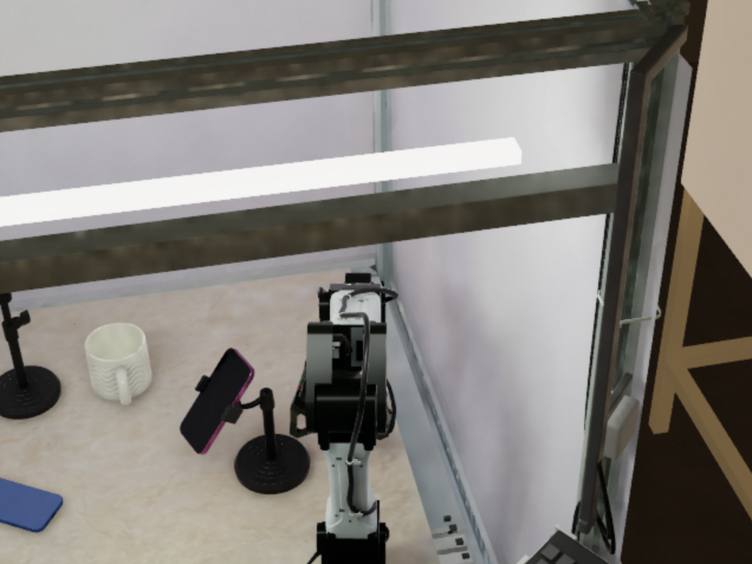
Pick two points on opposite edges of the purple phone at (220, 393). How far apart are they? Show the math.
Physical size ≈ 14.7 cm
Edge pixels: (190, 444), (243, 358)
Apparent size = √((243 - 190)² + (444 - 358)²) = 101 px
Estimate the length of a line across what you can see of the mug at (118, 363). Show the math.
Physical size ≈ 9.5 cm
Edge pixels: (88, 369), (148, 358)
Apparent size = √((148 - 88)² + (369 - 358)²) = 61 px
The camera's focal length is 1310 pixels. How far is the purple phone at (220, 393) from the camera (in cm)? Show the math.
Depth = focal length · physical size / apparent size = 1310 · 14.7 / 101 = 190.7 cm
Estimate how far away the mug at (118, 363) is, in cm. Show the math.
Depth = focal length · physical size / apparent size = 1310 · 9.5 / 61 = 204.0 cm
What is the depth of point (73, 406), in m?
2.078
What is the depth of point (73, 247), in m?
1.002
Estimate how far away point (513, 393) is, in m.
1.645
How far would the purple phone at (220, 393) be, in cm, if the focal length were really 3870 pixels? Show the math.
Depth = focal length · physical size / apparent size = 3870 · 14.7 / 101 = 563.3 cm
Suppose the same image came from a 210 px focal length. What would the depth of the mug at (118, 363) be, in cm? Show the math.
Depth = focal length · physical size / apparent size = 210 · 9.5 / 61 = 32.7 cm
